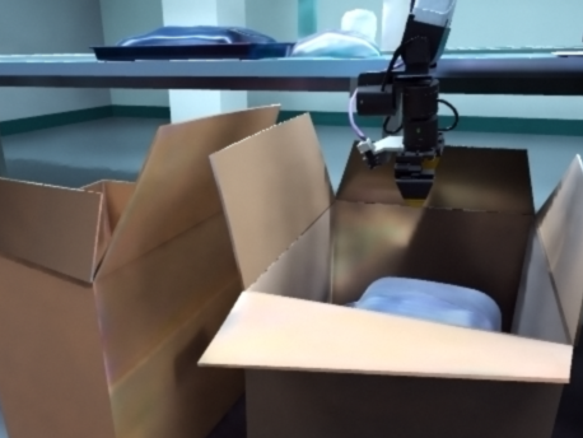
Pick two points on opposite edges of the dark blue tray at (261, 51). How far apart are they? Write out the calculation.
Physical size: about 46.9 cm
Edges: (95, 54), (290, 49)
Apparent size = sqrt((290 - 95)^2 + (54 - 49)^2) = 195 px
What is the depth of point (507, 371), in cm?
48.6
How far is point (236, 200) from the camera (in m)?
0.712
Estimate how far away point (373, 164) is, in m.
0.940
